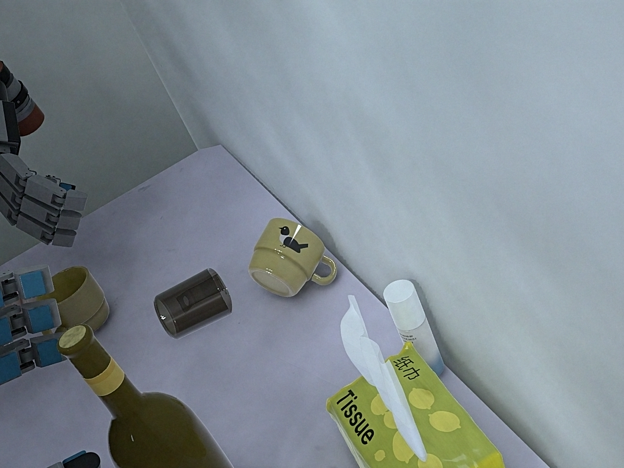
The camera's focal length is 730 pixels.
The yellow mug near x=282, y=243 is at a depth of 36 inches.
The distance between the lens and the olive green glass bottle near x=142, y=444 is 24 inches.
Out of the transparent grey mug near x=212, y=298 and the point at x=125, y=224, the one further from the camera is the point at x=125, y=224.
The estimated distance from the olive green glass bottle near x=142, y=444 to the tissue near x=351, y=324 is 8 inches.
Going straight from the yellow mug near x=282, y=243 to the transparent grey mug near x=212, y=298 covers 5 inches.
